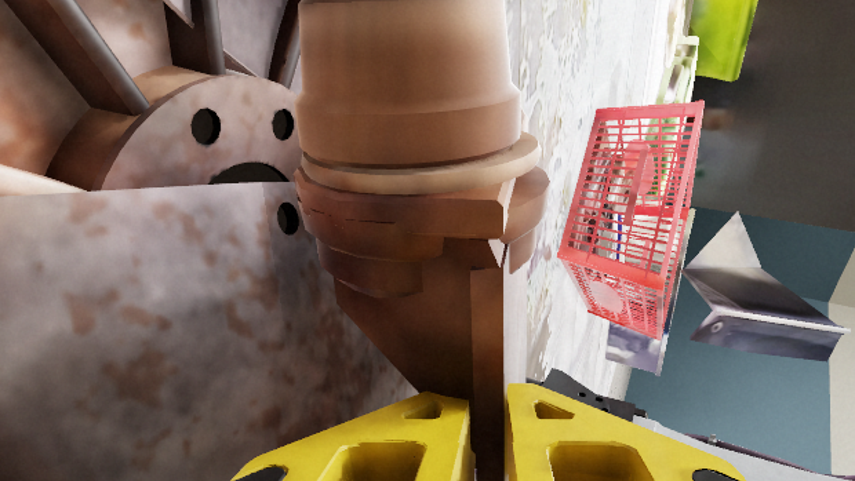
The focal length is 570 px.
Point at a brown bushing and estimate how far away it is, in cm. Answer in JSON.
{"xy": [377, 88], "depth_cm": 7.3}
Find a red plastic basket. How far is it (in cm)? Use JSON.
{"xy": [606, 303], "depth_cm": 95.4}
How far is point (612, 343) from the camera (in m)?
1.48
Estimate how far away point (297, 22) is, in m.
0.18
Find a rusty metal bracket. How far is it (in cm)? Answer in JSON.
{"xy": [476, 225], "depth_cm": 7.3}
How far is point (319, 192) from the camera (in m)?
0.08
